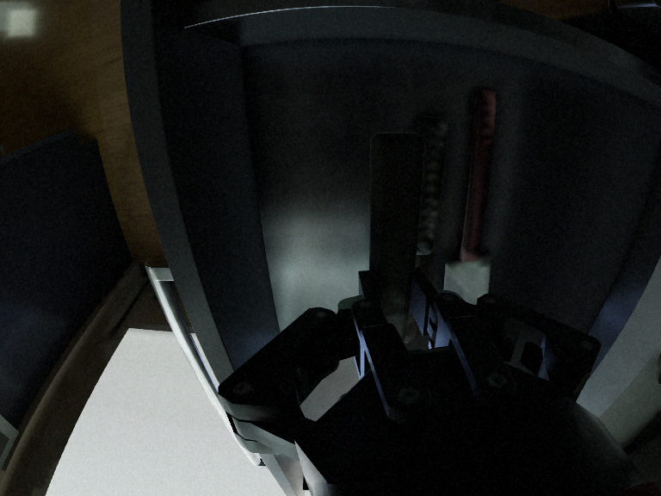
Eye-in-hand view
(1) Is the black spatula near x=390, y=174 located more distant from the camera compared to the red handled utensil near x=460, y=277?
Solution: No
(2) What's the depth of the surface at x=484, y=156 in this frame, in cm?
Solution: 23.2 cm
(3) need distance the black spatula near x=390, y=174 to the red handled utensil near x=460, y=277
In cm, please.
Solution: 20.6 cm
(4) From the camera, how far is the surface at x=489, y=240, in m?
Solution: 0.287 m
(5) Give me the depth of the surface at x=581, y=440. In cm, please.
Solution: 3.0 cm
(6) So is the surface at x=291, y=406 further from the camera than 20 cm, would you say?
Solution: No
